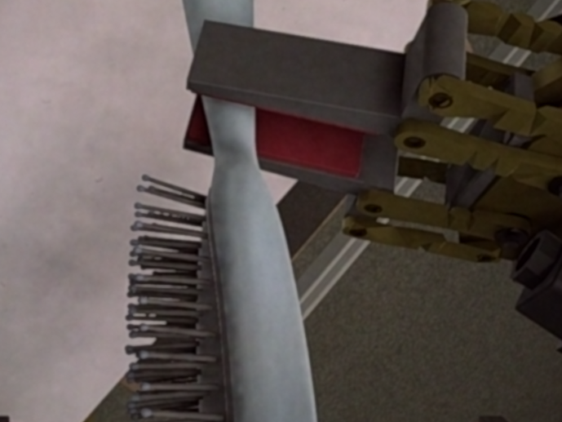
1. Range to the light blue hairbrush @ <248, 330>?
Close to 145 mm.
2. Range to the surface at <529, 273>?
Close to 197 mm.
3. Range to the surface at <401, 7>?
Close to 458 mm.
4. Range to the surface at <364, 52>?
Close to 198 mm.
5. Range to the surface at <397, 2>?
Close to 454 mm.
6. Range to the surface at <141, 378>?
Close to 166 mm.
